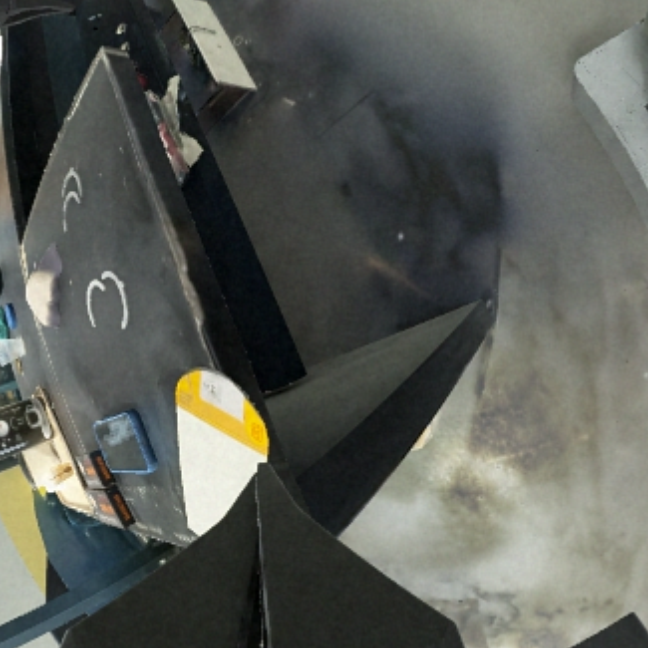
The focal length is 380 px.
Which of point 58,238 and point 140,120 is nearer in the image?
point 140,120

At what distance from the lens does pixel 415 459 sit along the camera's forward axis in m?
1.47

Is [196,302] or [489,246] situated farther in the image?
[489,246]

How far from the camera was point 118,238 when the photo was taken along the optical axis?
345 mm

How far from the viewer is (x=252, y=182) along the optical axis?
1.60 m

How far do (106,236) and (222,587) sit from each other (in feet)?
1.35

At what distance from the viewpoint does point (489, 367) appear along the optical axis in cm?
124.0

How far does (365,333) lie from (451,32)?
1188mm

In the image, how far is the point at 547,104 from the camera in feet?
3.04

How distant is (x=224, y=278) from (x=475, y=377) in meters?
0.92

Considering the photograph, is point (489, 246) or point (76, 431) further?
point (489, 246)

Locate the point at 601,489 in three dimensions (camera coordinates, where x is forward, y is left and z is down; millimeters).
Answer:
(1056, -1054, 592)

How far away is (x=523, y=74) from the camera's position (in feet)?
3.06

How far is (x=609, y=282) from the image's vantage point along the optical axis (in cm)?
96.2

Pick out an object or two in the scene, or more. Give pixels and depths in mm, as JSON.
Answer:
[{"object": "black printed jar", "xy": [22, 425], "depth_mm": 558}, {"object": "phone", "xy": [118, 429], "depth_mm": 415}, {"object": "white cloth", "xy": [40, 298], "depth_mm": 448}]

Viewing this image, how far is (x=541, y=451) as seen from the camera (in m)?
1.18

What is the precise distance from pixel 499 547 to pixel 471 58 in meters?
1.86

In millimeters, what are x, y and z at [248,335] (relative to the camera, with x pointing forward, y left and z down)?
(1059, 215, 34)
